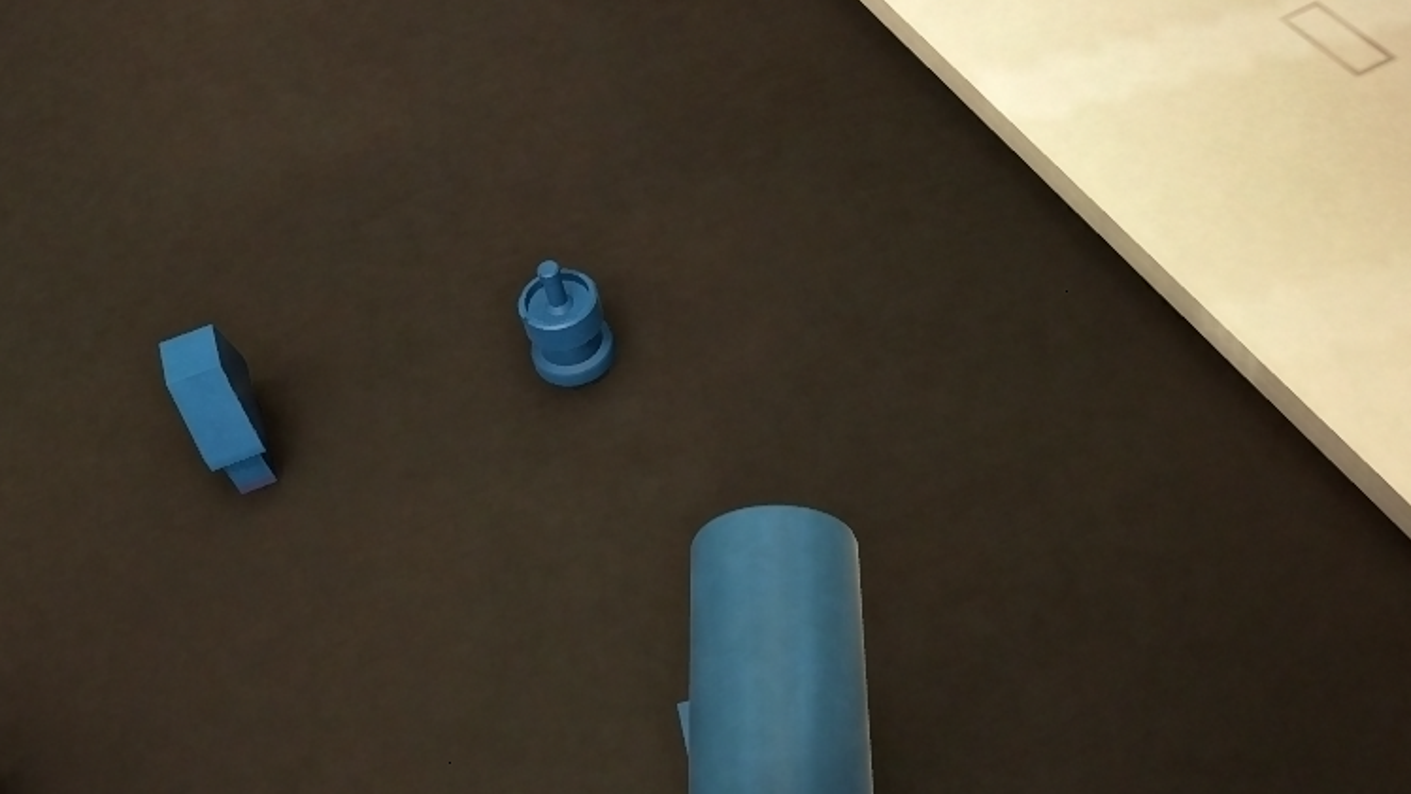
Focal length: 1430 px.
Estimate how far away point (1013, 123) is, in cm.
25.9
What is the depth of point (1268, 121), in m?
0.25
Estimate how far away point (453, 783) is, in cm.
20.9
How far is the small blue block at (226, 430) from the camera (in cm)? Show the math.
Actual span ≈ 2.9 cm
Endpoints: (190, 331), (249, 490)
Apparent span = √((249 − 190)² + (490 − 331)²) = 170 px
Distance = focal length × actual span / apparent span = 1430 × 2.9 / 170 = 24.4 cm
